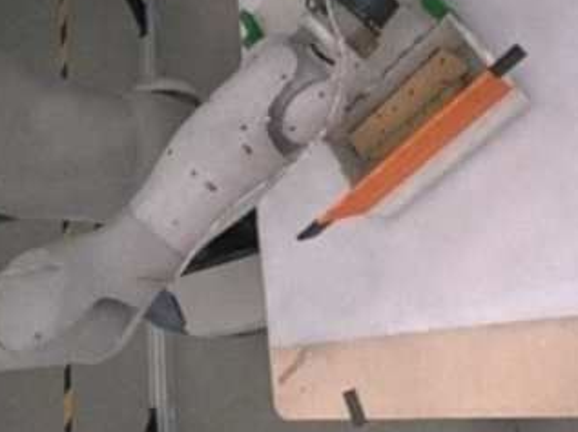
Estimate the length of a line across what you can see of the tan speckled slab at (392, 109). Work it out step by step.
Physical span ≈ 16.2 cm
Edge pixels: (353, 145), (455, 54)
Span in pixels = sqrt((455 - 353)^2 + (145 - 54)^2) = 137 px
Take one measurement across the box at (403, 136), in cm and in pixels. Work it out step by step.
Physical span ≈ 13.3 cm
Edge pixels: (364, 93), (439, 176)
Span in pixels = sqrt((439 - 364)^2 + (176 - 93)^2) = 112 px
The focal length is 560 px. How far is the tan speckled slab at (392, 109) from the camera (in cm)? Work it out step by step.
Distance from the camera = focal length * physical span / span in pixels = 560 * 16.2 / 137 = 66.2 cm
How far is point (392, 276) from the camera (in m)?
0.697
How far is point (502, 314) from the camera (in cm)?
61.8
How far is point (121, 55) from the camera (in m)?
2.241
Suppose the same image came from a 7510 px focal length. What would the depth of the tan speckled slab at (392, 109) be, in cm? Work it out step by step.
Distance from the camera = focal length * physical span / span in pixels = 7510 * 16.2 / 137 = 888.0 cm
